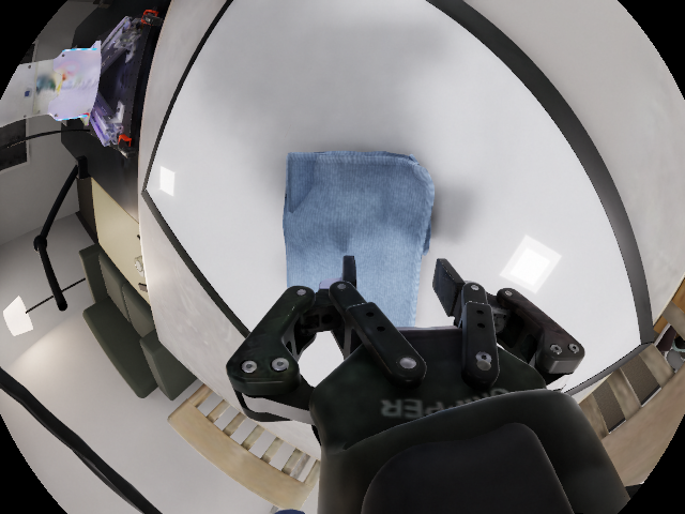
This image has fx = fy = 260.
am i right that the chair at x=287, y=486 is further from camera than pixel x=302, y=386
yes

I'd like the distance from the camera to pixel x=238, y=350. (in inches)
~3.1 inches

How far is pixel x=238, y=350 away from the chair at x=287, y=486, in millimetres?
~691 millimetres

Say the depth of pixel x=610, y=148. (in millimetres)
~114 millimetres

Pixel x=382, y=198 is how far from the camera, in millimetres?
~181 millimetres

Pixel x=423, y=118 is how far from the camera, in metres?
~0.161 metres

